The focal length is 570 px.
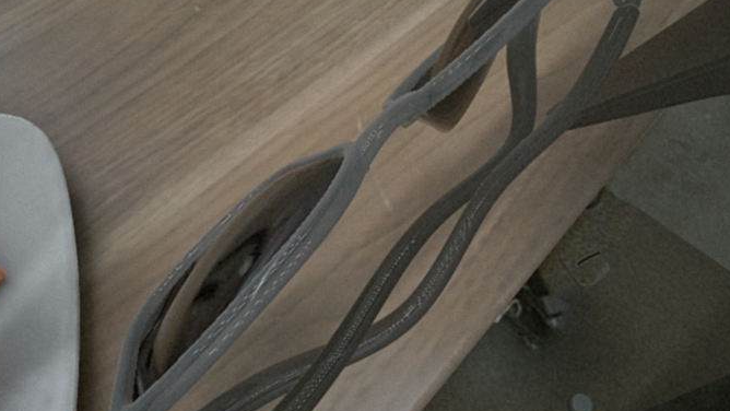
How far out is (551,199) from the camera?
0.22 metres

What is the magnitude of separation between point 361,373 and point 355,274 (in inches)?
1.30

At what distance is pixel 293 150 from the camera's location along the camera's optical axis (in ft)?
0.74

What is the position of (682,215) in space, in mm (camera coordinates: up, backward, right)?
(-21, -1137, 643)

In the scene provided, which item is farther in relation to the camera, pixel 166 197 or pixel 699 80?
pixel 166 197

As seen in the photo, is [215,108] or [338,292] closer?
[338,292]

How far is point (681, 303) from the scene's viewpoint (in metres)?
1.11

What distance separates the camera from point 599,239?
1175mm

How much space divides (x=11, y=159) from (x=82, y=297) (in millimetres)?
52

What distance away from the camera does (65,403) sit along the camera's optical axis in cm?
16.5

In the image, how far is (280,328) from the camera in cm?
19.3

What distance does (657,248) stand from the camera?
3.827ft

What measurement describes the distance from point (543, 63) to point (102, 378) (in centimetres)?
20.9

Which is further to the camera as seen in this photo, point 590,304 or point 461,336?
point 590,304

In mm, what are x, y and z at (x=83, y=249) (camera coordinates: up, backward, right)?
(-15, -205, -97)

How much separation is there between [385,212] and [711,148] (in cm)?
98.2

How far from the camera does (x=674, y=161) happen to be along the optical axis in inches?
41.66
